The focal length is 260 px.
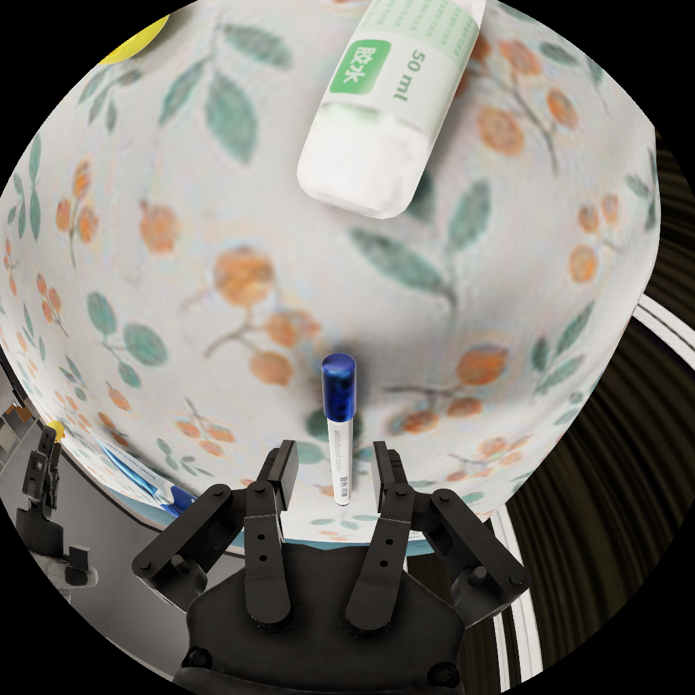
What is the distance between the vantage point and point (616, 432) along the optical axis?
10.30 inches

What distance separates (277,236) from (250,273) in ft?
0.07

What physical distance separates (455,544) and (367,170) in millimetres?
126

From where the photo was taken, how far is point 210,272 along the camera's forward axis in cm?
10.1

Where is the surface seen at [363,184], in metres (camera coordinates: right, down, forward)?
(0.004, -0.043, 0.060)

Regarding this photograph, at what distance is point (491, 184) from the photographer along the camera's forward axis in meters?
0.08

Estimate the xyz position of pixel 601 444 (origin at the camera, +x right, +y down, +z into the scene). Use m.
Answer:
(0.455, 0.174, 0.284)

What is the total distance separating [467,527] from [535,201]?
136 mm

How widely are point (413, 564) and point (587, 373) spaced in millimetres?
1349

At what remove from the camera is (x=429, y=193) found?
0.08m

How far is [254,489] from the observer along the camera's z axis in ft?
0.31

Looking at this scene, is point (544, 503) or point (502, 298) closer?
point (502, 298)

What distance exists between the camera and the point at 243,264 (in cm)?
10.0

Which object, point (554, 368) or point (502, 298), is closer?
point (502, 298)

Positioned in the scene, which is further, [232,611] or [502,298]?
[502,298]

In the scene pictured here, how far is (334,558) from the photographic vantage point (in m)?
0.07

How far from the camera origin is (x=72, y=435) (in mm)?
212

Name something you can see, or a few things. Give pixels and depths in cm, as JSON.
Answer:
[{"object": "white bottle", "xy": [417, 75], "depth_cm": 4.1}, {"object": "white marker pen", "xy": [344, 478], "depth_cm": 15.9}]
